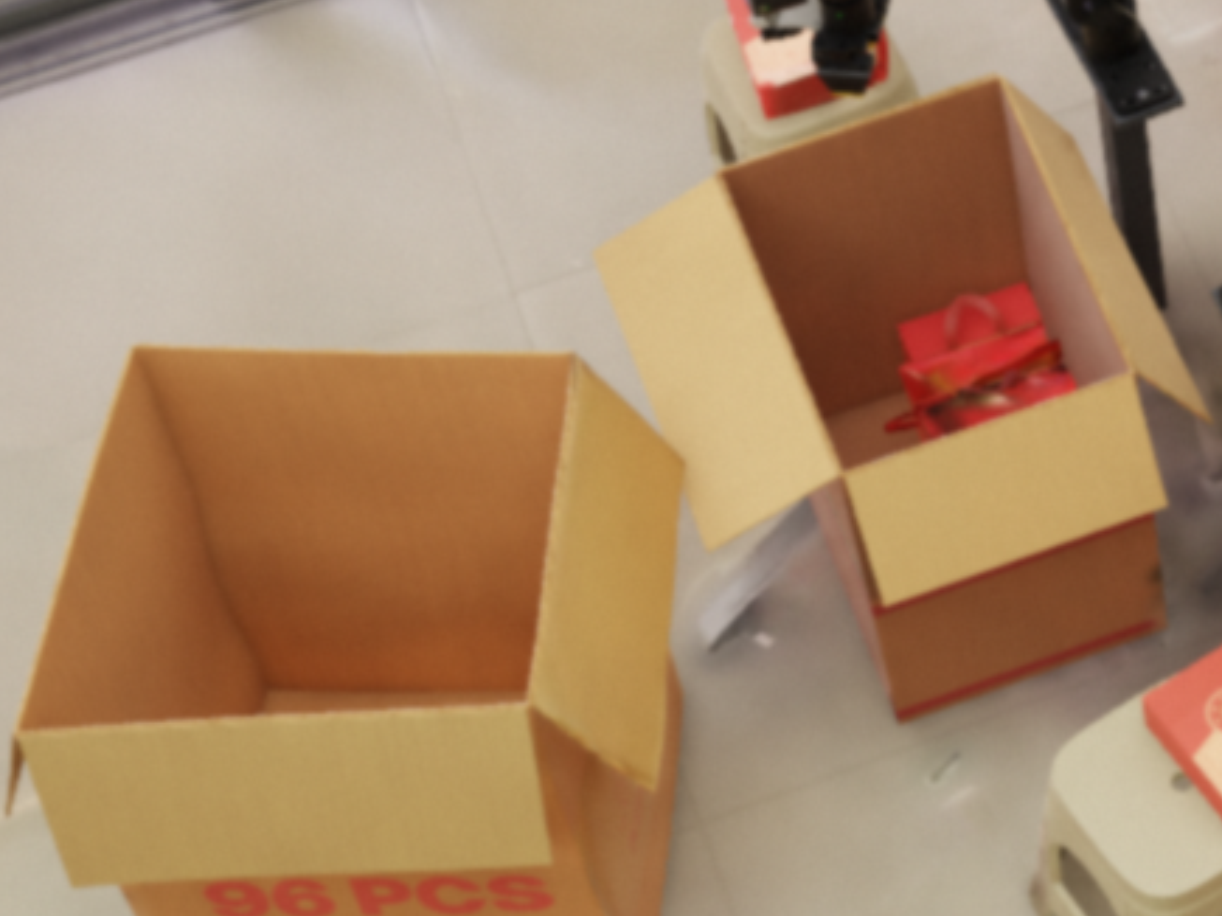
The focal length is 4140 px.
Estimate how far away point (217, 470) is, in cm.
440.3
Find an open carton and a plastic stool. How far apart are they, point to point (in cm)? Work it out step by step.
Open carton: pixel (925, 532), depth ≈ 435.1 cm
Plastic stool: pixel (1153, 830), depth ≈ 431.5 cm
Difference across the image ≈ 39.2 cm
Depth difference = 435.1 − 431.5 = 3.6 cm
Straight-line distance = √(difference across the image² + depth difference²) = √(39.2² + 3.6²) = 39.4 cm
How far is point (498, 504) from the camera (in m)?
4.444
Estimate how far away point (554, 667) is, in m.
4.025
